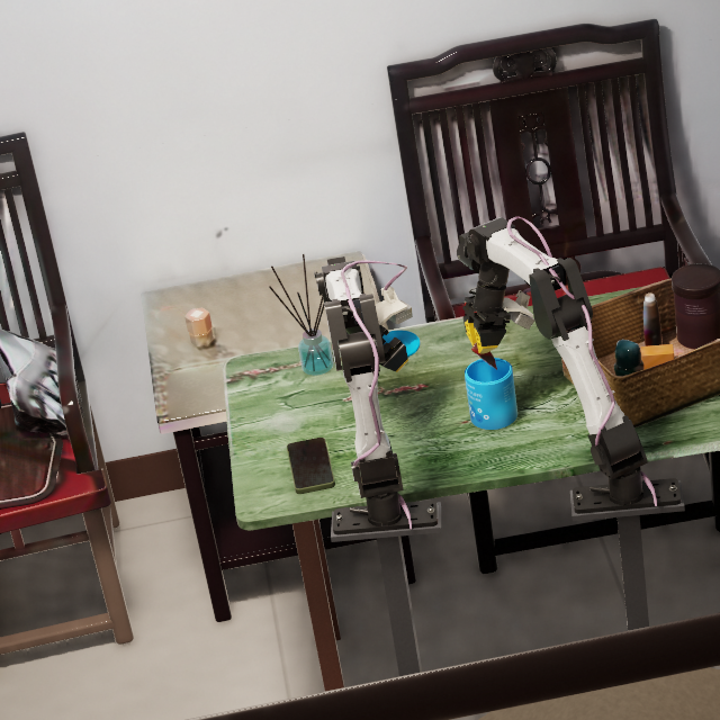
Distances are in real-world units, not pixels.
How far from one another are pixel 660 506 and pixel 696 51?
1521mm

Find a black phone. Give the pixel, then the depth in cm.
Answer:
[321, 475], 440.6 cm

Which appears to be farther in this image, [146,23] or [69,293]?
[69,293]

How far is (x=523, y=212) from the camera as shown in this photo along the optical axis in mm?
5336

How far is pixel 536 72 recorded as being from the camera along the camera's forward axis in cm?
522.1

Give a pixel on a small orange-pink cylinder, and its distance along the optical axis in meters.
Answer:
(199, 331), 5.141 meters

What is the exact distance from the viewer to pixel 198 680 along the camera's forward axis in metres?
5.115

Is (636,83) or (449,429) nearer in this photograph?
(449,429)

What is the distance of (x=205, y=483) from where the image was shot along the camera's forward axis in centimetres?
546.6

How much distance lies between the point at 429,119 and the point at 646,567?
1167 millimetres

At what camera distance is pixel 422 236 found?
17.461 ft

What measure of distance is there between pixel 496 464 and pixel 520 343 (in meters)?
0.424

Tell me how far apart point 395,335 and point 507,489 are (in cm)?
118.3

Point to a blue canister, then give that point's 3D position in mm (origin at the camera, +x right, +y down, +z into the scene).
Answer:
(489, 410), at (259, 100, 4445)

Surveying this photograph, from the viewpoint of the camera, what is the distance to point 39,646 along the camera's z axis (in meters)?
5.295

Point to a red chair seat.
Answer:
(88,486)

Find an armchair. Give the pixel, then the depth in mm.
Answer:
(521, 91), 5227 mm

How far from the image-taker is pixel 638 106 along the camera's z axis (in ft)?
17.314

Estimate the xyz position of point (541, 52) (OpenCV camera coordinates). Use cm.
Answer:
(42.2, -71.5, 518.7)

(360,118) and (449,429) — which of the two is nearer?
(449,429)

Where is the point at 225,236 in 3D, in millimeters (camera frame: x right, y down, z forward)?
(-324, -297, 5380)

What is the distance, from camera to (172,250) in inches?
211.79
